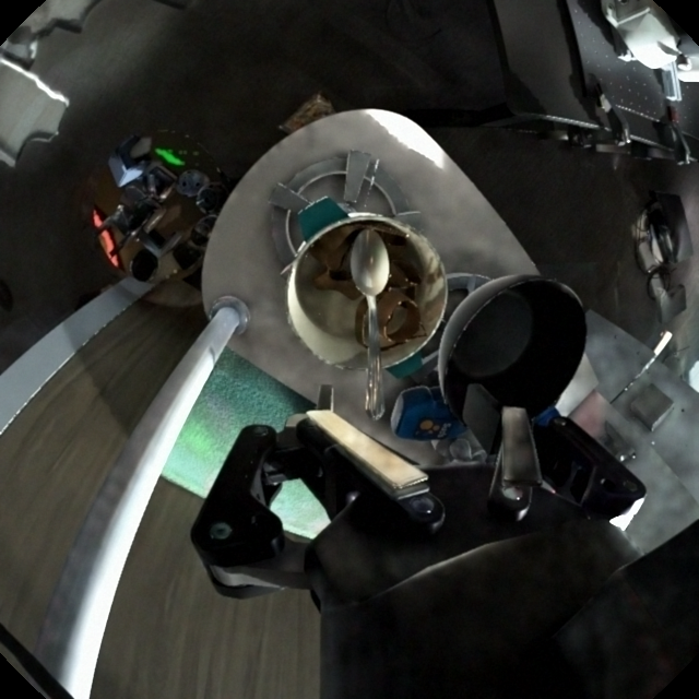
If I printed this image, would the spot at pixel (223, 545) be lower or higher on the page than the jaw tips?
Lower
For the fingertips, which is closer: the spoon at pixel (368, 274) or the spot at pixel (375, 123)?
The spoon
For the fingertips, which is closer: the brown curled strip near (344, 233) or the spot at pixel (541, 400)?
The brown curled strip near (344, 233)
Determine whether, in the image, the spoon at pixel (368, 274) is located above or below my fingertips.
Above
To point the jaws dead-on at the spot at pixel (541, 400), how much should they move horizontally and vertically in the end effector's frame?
Right 0.196 m; down 0.075 m
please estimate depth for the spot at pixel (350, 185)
0.245 m
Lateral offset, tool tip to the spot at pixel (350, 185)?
Left 0.023 m
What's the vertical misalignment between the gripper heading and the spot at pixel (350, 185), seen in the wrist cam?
Up 0.134 m
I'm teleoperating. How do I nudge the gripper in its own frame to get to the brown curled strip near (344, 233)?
Left 0.028 m; up 0.090 m; forward 0.096 m
